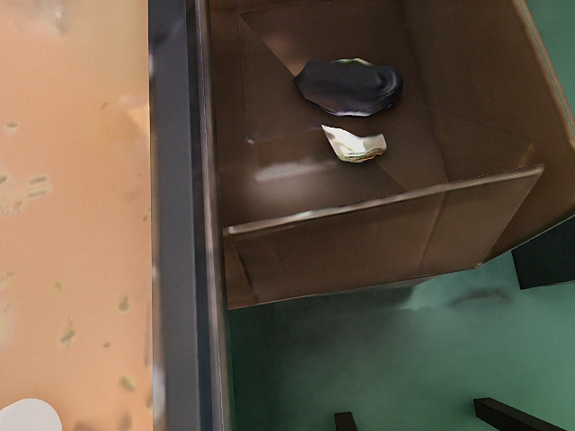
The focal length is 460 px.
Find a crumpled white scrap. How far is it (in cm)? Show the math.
Location: (365, 151)
Opposite edges: (329, 142), (385, 150)
Span in the image = sqrt((385 - 329)^2 + (150 - 142)^2) = 57 px
Actual span ≈ 5.9 cm
Depth = focal length * actual span / span in the image = 460 * 5.9 / 57 = 47.6 cm
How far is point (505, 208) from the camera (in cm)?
35.6
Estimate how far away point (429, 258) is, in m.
0.424
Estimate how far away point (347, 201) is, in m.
0.497
